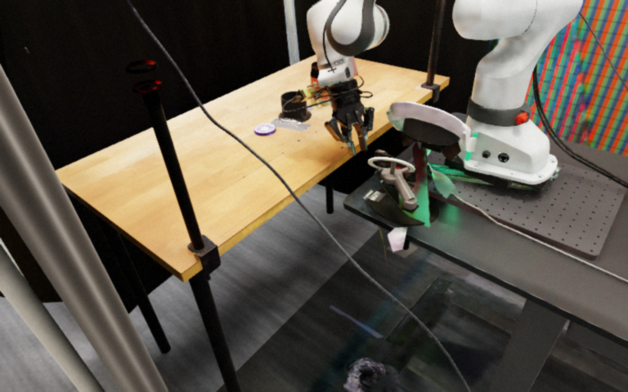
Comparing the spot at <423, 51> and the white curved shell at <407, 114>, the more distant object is the spot at <423, 51>.
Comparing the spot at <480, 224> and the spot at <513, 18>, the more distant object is the spot at <480, 224>.
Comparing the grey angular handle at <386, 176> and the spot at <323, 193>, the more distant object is the spot at <323, 193>.
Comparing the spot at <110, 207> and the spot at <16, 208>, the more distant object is the spot at <110, 207>.
